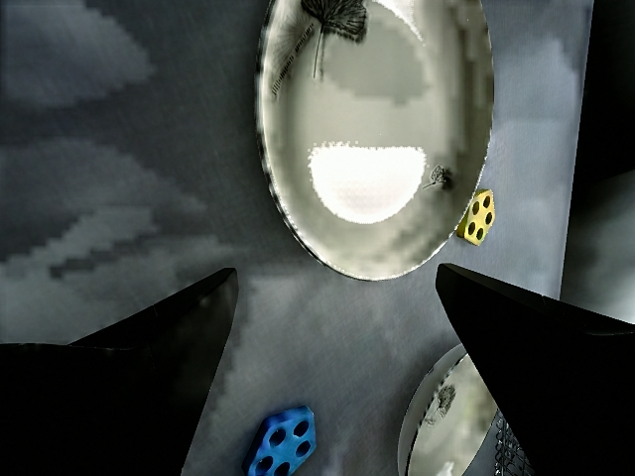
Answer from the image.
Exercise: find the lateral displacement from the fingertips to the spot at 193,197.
left: 62 mm

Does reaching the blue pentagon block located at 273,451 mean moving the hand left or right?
left

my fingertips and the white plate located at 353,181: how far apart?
85 mm

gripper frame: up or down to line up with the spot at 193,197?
up

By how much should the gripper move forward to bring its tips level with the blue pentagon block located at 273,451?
30 mm

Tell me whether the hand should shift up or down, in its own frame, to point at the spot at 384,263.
down

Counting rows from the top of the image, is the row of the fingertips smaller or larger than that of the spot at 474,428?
smaller

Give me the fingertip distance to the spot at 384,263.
84 mm

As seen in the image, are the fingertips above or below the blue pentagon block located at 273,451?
above

